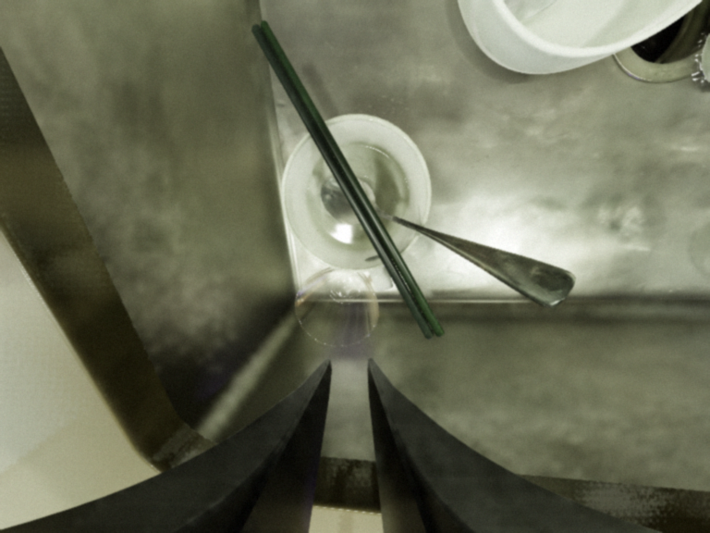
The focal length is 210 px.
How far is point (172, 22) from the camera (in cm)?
11.9
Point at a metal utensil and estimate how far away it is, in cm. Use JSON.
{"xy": [544, 288], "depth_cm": 10.8}
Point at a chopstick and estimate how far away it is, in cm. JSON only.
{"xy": [260, 35], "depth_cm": 11.8}
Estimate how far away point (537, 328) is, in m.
0.214
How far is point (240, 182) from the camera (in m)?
0.174
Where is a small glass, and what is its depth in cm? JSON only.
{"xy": [318, 303], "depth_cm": 22.5}
